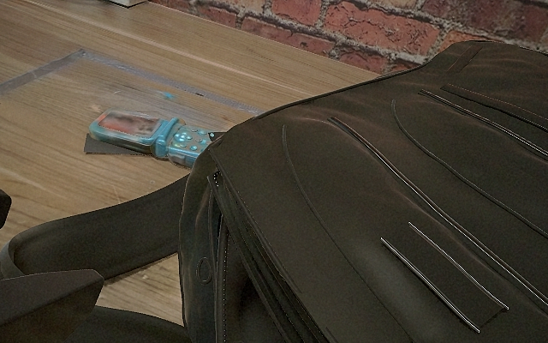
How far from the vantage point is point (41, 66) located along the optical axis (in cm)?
52.2

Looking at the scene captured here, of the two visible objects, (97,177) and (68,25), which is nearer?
(97,177)

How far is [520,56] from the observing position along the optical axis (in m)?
0.399

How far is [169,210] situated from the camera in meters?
0.333

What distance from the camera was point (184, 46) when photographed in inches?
25.87

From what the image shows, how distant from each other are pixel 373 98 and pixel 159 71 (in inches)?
13.83

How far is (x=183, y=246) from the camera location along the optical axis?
25.9 centimetres

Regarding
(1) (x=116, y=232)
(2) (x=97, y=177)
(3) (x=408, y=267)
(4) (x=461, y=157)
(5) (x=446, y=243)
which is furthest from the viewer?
(2) (x=97, y=177)

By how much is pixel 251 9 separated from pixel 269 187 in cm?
62.0

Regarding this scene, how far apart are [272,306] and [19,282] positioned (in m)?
0.117

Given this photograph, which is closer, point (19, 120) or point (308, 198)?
point (308, 198)

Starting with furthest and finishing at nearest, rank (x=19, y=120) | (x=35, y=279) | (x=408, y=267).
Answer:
(x=19, y=120)
(x=408, y=267)
(x=35, y=279)

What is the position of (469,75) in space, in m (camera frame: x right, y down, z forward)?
(0.178, -0.087, 0.366)

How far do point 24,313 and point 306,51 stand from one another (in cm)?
73.3

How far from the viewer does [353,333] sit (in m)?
0.152

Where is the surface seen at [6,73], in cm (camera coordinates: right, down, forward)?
(-32.8, -12.0, 49.3)

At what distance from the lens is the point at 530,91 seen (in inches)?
13.22

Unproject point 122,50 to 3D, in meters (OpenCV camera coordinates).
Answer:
(-0.228, -0.182, 0.603)

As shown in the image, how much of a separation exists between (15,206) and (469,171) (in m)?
0.354

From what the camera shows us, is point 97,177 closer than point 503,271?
No

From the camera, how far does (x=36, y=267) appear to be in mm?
260

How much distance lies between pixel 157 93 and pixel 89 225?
0.277 m

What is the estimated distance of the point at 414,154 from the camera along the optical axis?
0.271 m
